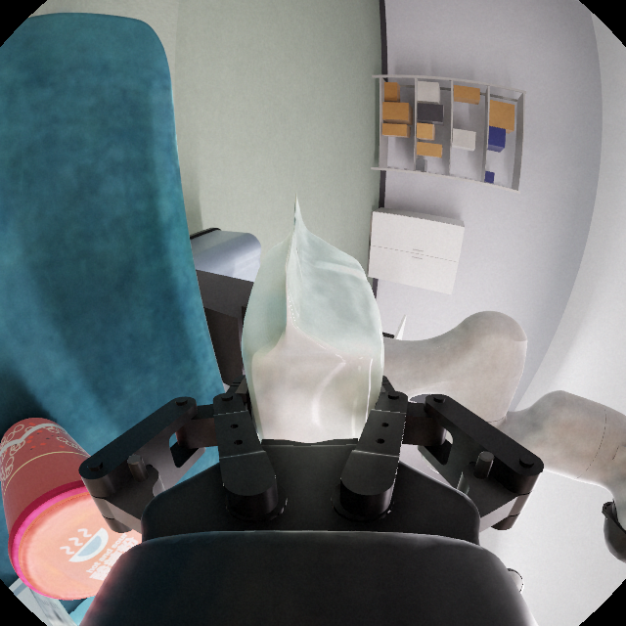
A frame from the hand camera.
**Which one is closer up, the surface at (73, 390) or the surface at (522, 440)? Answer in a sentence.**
Of the surface at (522, 440) and the surface at (73, 390), the one nearer the lens is the surface at (73, 390).

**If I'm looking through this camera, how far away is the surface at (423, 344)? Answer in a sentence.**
The camera is separated from the surface at (423, 344) by 0.353 m.

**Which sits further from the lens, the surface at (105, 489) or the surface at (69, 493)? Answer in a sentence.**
When the surface at (69, 493) and the surface at (105, 489) are compared by camera distance, the farther is the surface at (69, 493).

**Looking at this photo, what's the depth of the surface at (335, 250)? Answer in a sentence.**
Relative to the camera, the surface at (335, 250) sits at a depth of 0.175 m.

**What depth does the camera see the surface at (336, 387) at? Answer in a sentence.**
The distance from the camera to the surface at (336, 387) is 0.100 m.

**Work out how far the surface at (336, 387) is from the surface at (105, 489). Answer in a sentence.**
The distance from the surface at (336, 387) to the surface at (105, 489) is 0.085 m.

